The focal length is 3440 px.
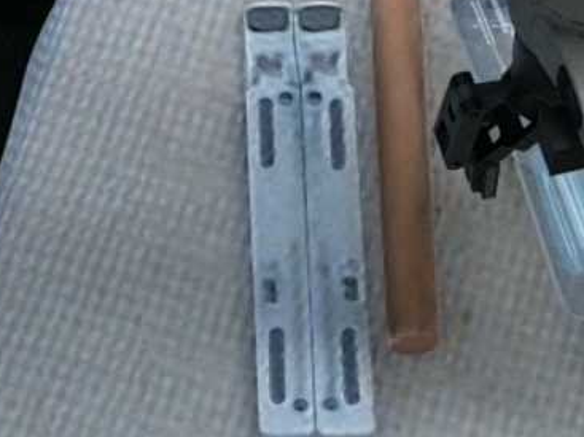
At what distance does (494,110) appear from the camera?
1.822m

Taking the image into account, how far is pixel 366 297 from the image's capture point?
187.9 centimetres

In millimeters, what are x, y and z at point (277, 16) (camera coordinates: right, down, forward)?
(-8, -115, 1966)

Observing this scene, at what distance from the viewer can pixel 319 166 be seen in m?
1.919

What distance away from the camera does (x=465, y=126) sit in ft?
5.860

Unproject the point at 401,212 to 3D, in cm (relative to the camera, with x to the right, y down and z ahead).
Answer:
(6.0, -0.4, 189.0)

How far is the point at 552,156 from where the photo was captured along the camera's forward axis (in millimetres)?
1701

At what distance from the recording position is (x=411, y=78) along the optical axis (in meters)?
1.934

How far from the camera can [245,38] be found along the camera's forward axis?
196.1cm

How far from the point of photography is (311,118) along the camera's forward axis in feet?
6.347

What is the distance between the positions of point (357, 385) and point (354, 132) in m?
0.160
